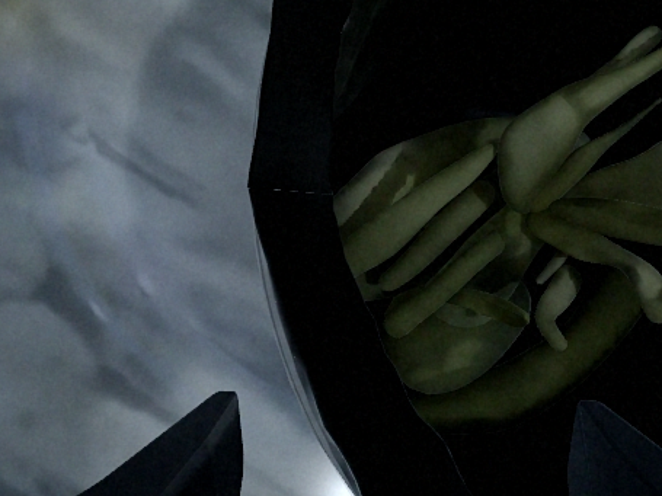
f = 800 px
### How long would a straight line from the green plant at column 459, row 274 to the surface at column 584, row 194 be?
roughly 6.2 cm

### i need the depth for the green plant at column 459, row 274
roughly 33.9 cm

### Which one's nearer, the surface at column 189, row 95 or the surface at column 229, row 483?
the surface at column 229, row 483

### Say whether the surface at column 35, row 476 is located less than 50 cm from the camera that shot this. (yes/no)
yes

